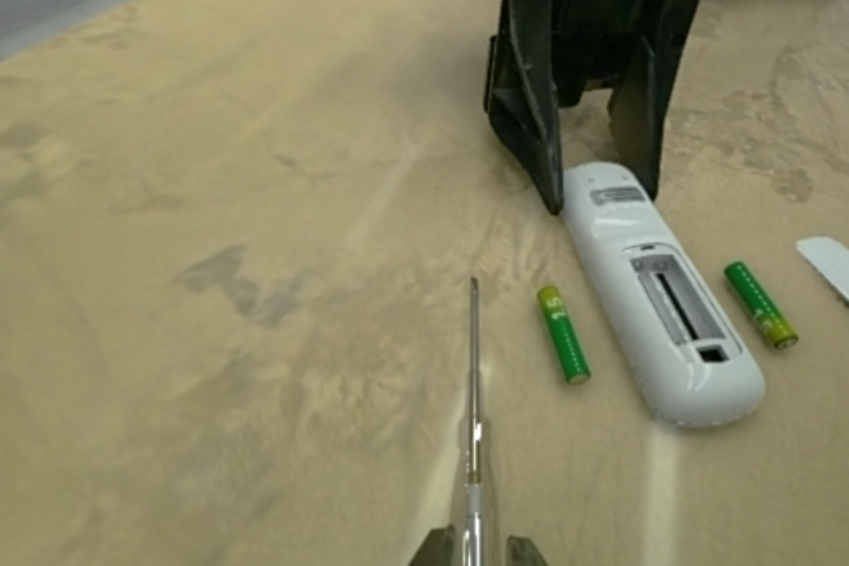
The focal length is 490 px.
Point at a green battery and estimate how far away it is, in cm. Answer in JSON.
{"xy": [772, 321], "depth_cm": 21.0}
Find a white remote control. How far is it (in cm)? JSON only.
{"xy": [678, 362], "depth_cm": 18.1}
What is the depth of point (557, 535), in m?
0.16
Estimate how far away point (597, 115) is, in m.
0.33
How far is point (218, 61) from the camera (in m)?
0.35
